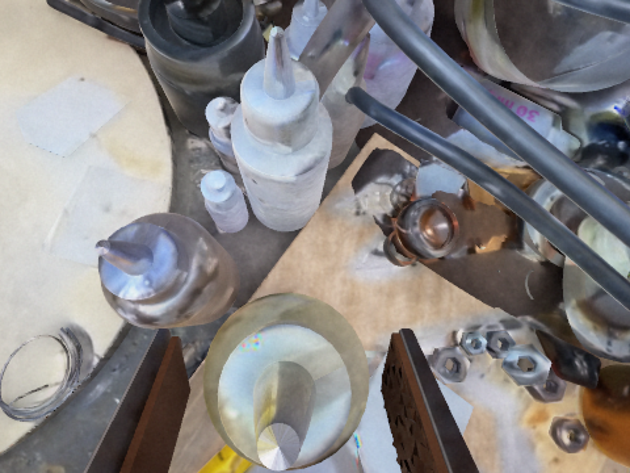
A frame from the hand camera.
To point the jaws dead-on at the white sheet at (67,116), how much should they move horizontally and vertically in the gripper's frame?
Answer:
Left 0.148 m; up 0.035 m.
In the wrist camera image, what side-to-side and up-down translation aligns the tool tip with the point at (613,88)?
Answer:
Right 0.186 m; up 0.057 m.
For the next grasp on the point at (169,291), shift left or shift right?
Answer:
Left.
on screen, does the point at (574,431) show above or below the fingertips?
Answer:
Below.
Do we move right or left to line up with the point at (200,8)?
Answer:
Left.
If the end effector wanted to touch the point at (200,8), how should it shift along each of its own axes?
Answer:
Left 0.040 m; up 0.094 m; forward 0.123 m.
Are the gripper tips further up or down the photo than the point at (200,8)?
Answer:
Down.
